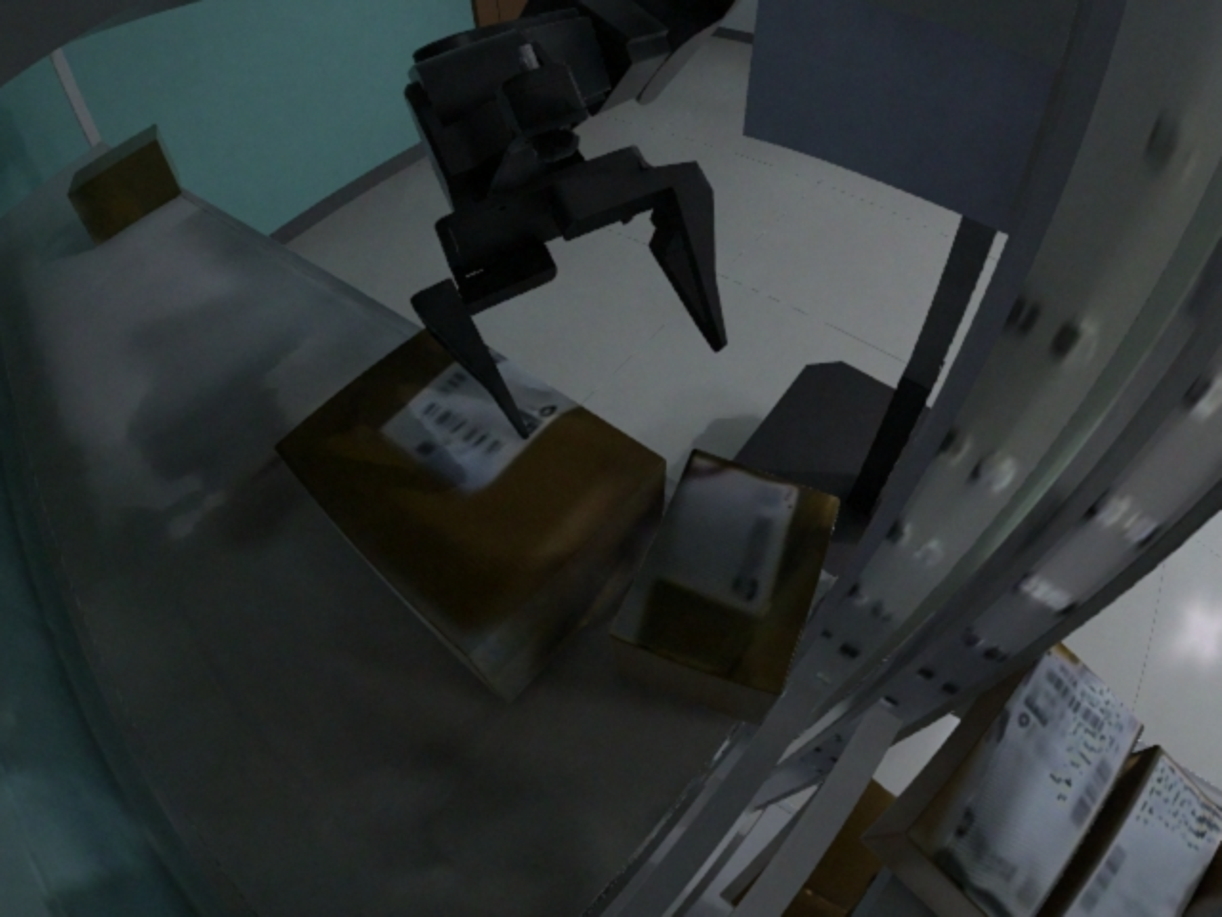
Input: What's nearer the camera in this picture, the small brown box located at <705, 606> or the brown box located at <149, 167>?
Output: the small brown box
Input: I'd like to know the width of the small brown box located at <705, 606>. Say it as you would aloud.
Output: eighty-three millimetres
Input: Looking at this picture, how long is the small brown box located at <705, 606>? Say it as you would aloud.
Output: one hundred twenty-six millimetres
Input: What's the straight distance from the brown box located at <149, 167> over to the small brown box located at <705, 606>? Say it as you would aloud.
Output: nine hundred ninety-six millimetres
